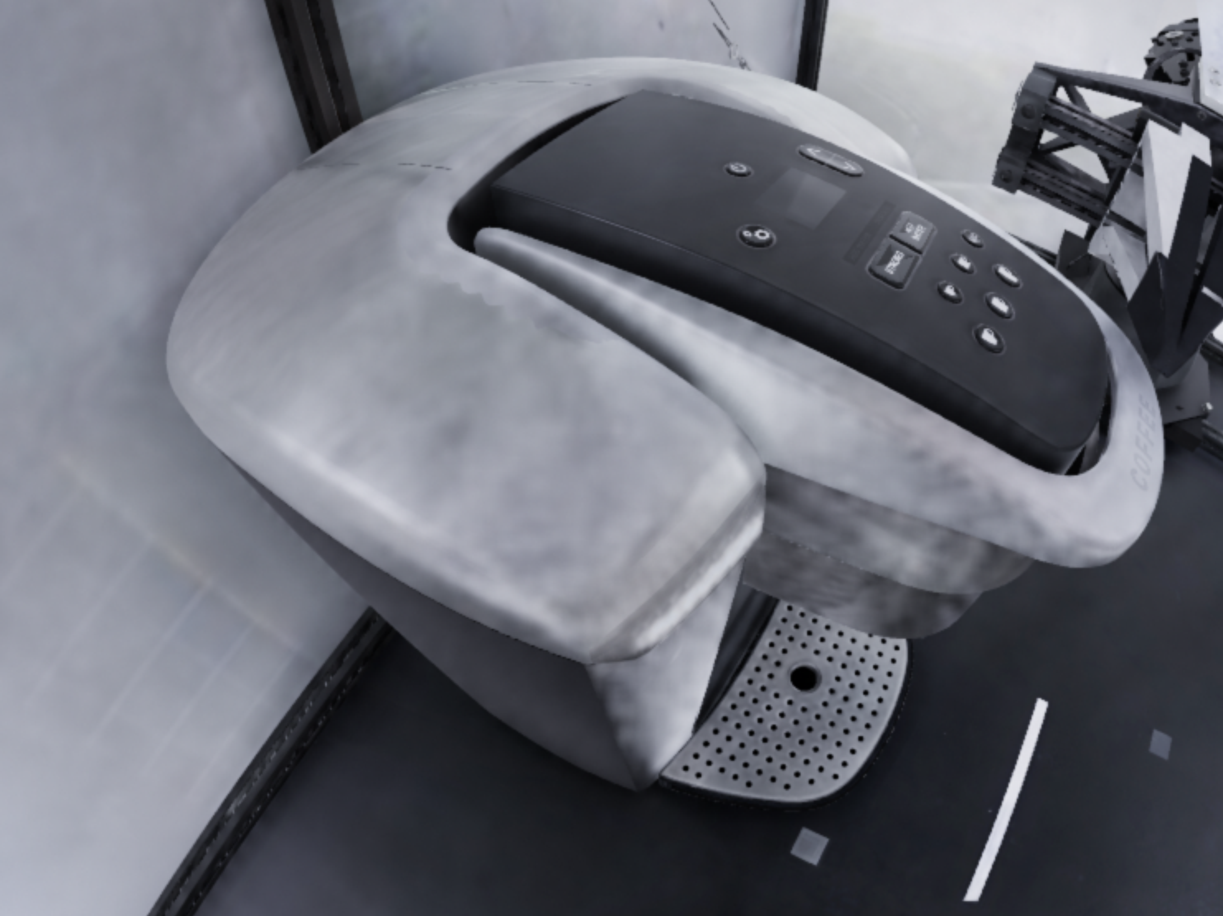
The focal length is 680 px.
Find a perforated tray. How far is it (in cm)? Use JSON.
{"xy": [796, 791], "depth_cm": 35.7}
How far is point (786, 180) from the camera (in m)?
0.164
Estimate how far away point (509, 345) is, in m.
0.144
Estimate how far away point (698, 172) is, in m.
0.164
